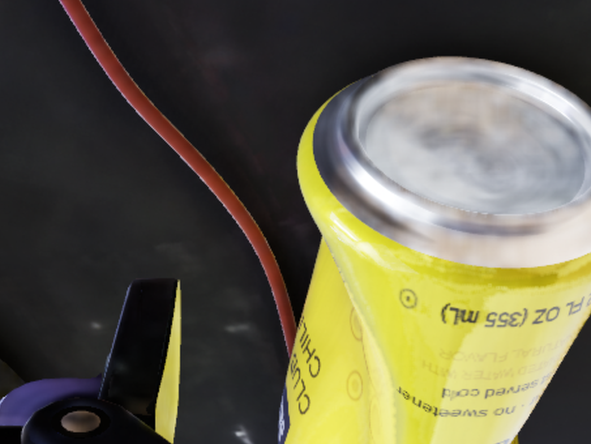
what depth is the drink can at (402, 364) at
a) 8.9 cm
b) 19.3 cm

b

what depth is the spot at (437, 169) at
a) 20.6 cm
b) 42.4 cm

a

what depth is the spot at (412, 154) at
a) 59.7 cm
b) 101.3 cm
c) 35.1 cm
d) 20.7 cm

d

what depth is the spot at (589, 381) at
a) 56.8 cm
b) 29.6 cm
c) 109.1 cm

b

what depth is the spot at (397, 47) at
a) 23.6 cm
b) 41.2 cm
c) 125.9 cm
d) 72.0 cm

a

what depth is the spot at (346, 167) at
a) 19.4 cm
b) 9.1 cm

a

